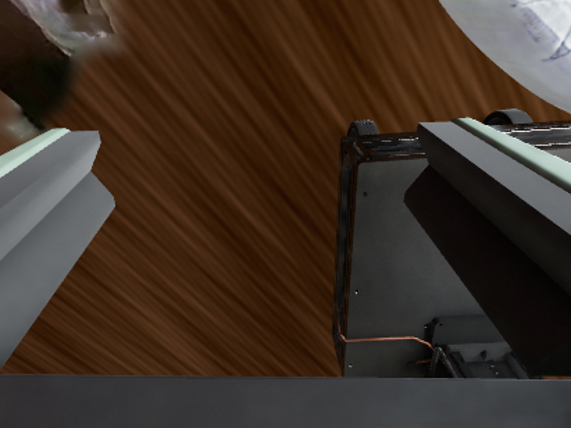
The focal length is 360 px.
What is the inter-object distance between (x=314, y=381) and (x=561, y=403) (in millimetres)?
17

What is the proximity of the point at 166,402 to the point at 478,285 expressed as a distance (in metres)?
0.058

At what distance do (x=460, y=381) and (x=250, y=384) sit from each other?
15 mm

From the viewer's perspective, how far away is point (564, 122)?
0.763m

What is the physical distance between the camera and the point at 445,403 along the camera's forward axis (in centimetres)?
2.8

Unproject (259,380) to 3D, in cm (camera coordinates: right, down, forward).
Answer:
(-0.2, 1.2, 2.8)

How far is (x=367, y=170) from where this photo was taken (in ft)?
2.083

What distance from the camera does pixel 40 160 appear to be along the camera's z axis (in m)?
0.065

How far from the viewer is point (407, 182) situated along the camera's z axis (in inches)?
25.83

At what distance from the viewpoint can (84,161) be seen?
76 millimetres

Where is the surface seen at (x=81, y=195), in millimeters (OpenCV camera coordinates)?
(-50, -5, 80)

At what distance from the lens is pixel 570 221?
0.168 ft

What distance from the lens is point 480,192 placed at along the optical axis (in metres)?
0.067

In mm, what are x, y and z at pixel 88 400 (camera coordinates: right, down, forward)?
(-15, 13, 25)

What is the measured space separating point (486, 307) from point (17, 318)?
7.7 cm

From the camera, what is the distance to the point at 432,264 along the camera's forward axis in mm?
759

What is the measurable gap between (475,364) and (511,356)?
0.227ft
